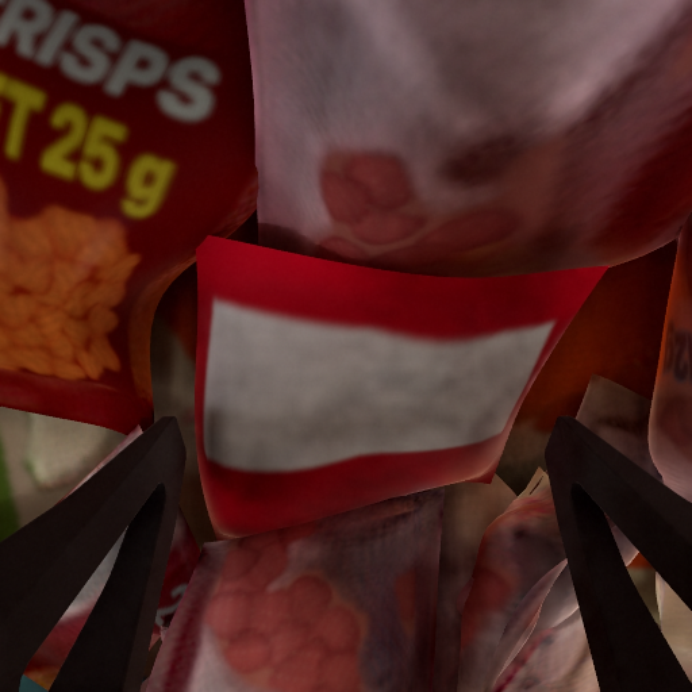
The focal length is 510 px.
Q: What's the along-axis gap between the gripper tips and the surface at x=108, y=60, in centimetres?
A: 2.5cm
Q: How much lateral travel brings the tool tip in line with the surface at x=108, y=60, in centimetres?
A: Left: 4.9cm
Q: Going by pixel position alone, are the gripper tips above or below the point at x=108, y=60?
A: Below
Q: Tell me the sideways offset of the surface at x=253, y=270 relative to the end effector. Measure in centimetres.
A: Left: 2.4cm
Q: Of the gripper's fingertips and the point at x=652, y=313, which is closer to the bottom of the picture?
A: The gripper's fingertips
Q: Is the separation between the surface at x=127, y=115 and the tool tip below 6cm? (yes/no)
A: No
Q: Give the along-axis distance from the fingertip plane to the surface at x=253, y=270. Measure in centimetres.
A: 1.2cm
